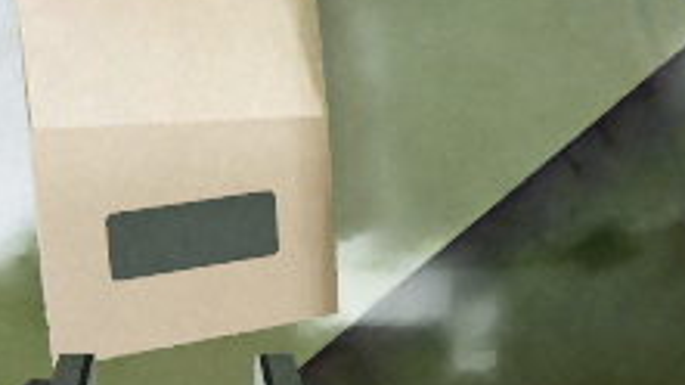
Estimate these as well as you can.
Range to the point at [172, 163]? (in cm) Leave out the unit. Answer: 43.2
Range to the point at [540, 135]? (in cm) Leave out the unit. Answer: 54.1
Range to the point at [168, 221]? (in cm) Leave out the unit. Answer: 43.5
Range to the point at [144, 169]? (in cm) Leave out the unit. Answer: 42.7
